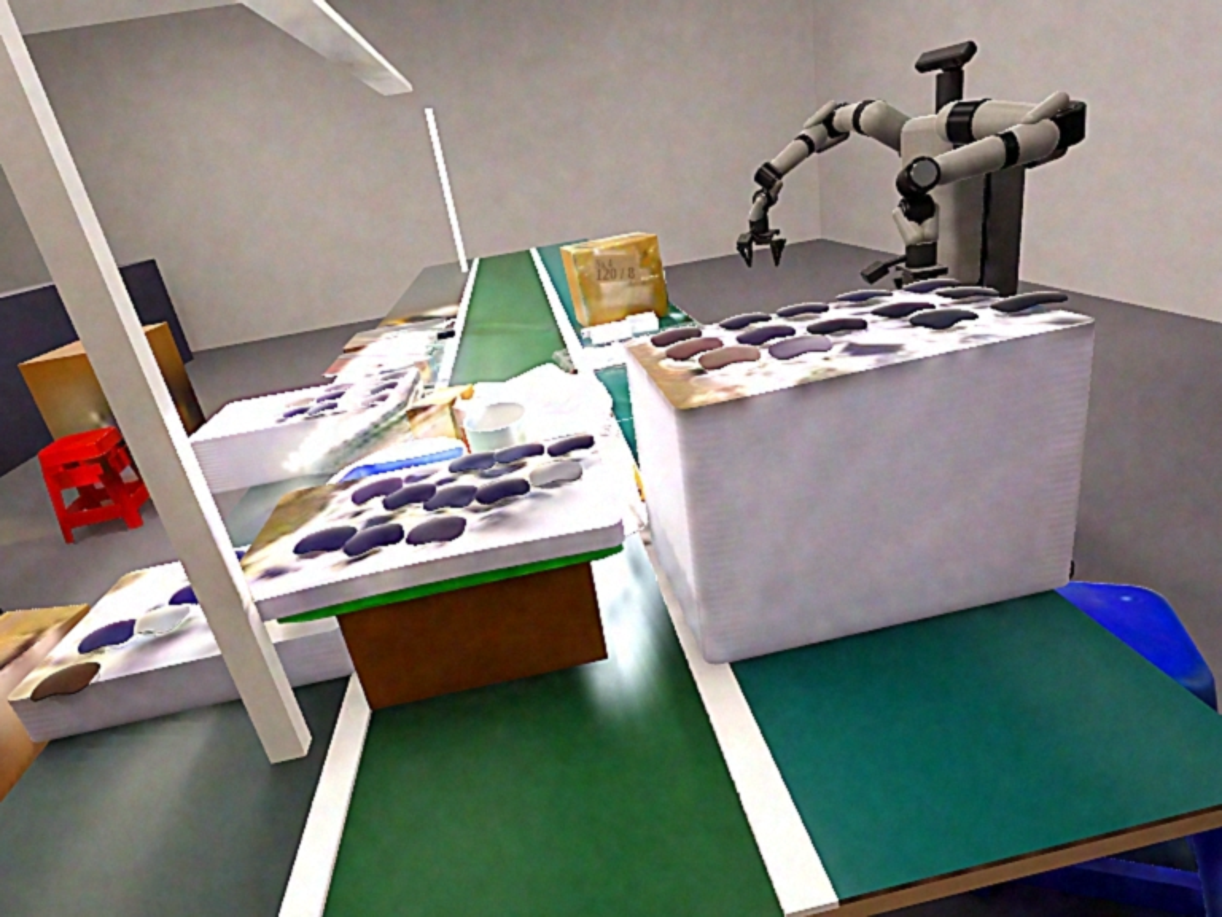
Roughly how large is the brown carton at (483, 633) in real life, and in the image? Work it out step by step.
True size ≈ 30.0 cm
Endpoints: (353, 662), (599, 609)
Size in pixels = √((599 − 353)² + (662 − 609)²) = 252 px
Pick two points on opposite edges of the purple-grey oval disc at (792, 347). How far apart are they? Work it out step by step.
True size ≈ 7.1 cm
Endpoints: (768, 352), (830, 340)
Size in pixels = √((830 − 768)² + (352 − 340)²) = 63 px
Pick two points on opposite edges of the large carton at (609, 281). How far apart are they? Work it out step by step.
True size ≈ 35.7 cm
Endpoints: (569, 288), (663, 272)
Size in pixels = √((663 − 569)² + (288 − 272)²) = 95 px
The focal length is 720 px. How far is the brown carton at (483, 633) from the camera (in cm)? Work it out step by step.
Depth = focal length × true size ÷ size in pixels = 720 × 30.0 ÷ 252 = 85.7 cm
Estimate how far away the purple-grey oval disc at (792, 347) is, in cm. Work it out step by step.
Depth = focal length × true size ÷ size in pixels = 720 × 7.1 ÷ 63 = 81.1 cm
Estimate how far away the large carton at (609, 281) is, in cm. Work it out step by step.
Depth = focal length × true size ÷ size in pixels = 720 × 35.7 ÷ 95 = 270.6 cm
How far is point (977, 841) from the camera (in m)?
0.610
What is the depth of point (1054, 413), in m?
0.800
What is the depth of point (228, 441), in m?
1.623
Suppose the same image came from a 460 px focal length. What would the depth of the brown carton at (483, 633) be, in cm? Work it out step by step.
Depth = focal length × true size ÷ size in pixels = 460 × 30.0 ÷ 252 = 54.8 cm
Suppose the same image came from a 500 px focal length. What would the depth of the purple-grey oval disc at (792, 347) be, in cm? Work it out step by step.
Depth = focal length × true size ÷ size in pixels = 500 × 7.1 ÷ 63 = 56.3 cm
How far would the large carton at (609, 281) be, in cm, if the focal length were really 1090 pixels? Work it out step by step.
Depth = focal length × true size ÷ size in pixels = 1090 × 35.7 ÷ 95 = 409.6 cm
